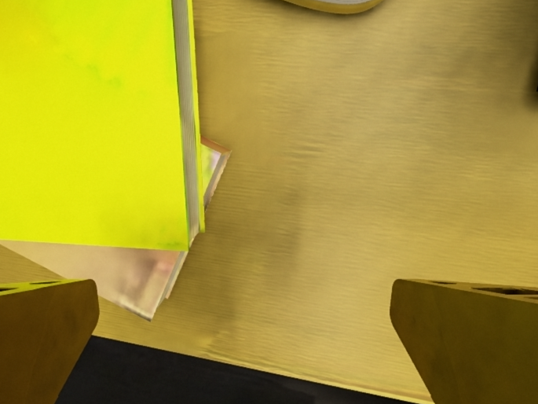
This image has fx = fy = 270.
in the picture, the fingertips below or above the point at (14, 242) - below
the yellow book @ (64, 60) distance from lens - 7 in
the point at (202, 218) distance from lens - 9 in
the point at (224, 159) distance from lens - 9 in
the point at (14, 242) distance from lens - 10 in
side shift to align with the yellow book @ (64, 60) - left 4 in
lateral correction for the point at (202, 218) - left
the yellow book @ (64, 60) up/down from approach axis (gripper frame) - up 4 in
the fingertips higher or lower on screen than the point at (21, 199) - lower
